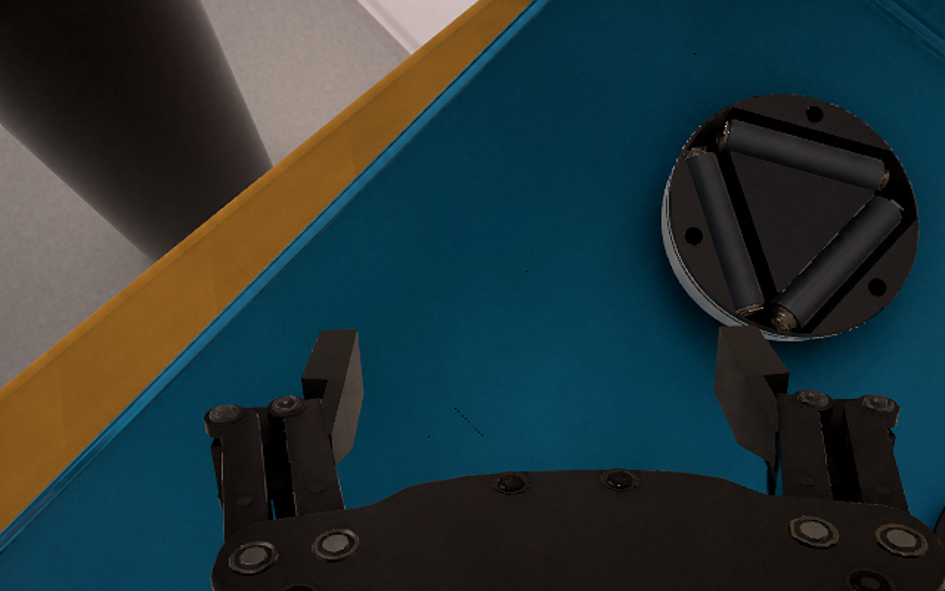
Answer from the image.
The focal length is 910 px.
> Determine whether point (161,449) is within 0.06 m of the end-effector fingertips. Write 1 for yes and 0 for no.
0
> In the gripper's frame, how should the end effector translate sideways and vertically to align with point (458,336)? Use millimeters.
17 mm left, 26 mm down
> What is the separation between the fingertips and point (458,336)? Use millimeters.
around 69 mm
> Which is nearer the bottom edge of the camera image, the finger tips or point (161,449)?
point (161,449)
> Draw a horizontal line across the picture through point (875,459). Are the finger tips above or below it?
above
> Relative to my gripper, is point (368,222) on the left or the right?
left
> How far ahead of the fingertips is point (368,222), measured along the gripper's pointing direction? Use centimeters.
around 8.0 cm
